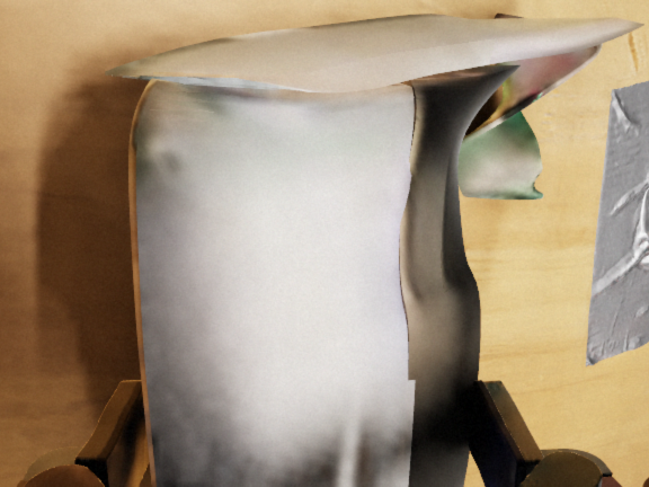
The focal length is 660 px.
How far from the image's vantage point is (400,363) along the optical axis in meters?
0.148

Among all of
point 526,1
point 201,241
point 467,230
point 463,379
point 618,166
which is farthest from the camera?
point 618,166

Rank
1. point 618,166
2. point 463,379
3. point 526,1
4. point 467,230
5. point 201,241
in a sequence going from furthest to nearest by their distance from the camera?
point 618,166 → point 467,230 → point 526,1 → point 463,379 → point 201,241

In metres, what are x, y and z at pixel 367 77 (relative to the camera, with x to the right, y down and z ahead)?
(0.009, -0.034, 0.134)

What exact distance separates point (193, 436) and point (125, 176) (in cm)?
8.9

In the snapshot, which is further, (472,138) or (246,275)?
(472,138)

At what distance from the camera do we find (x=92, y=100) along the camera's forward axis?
0.174 m

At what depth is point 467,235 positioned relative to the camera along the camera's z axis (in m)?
0.248

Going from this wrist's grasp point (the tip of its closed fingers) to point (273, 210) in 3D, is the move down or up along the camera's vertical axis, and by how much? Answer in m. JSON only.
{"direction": "up", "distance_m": 0.048}

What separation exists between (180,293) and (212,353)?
0.041ft

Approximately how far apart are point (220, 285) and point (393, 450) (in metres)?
0.063

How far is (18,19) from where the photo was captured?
16.0 centimetres

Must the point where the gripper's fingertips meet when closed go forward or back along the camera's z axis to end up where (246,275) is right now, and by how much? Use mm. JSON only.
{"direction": "back", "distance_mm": 64}

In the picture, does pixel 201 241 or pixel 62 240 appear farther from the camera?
pixel 62 240

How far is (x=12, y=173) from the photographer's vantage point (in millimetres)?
170

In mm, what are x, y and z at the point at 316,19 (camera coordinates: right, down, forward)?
(-3, -66, 195)

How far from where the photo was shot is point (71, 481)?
0.422 ft

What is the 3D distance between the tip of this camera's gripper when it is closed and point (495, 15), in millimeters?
136

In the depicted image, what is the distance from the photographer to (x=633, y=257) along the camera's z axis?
29.4 centimetres

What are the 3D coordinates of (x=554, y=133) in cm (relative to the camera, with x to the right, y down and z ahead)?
(8.6, -4.1, 25.1)

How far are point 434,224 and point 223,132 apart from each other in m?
0.058

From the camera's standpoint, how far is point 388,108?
16.1 centimetres

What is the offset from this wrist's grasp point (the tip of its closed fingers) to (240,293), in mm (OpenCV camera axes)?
(-12, -32, -65)

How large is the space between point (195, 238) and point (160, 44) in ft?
0.268

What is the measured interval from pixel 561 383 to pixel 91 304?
0.212 meters

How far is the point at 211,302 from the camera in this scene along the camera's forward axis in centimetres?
12.0

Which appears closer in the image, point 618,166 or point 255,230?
point 255,230
